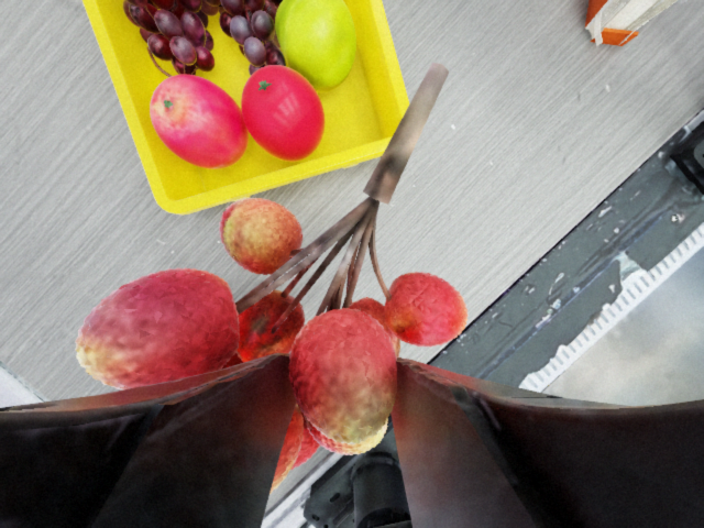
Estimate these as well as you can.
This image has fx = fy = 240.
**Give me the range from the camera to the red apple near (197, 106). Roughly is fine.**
about 20 centimeters

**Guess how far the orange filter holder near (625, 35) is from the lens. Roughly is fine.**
about 27 centimeters

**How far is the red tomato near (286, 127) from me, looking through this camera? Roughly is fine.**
about 21 centimeters

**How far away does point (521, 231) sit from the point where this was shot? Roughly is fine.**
about 30 centimeters

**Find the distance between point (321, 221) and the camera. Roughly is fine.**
about 29 centimeters

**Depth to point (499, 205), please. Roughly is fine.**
about 29 centimeters

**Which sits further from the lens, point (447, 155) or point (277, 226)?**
point (447, 155)

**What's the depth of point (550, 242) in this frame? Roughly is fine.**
about 30 centimeters

